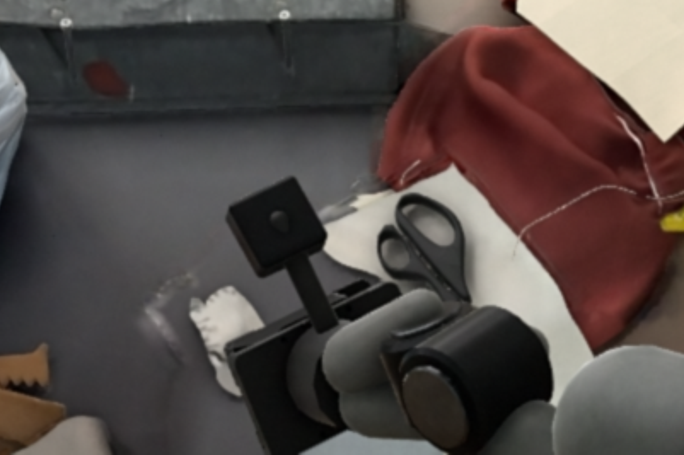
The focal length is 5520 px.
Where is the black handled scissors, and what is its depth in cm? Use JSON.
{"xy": [454, 253], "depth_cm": 318.5}
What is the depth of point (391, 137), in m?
3.247
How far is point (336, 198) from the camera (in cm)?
324.3
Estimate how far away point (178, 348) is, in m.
3.165
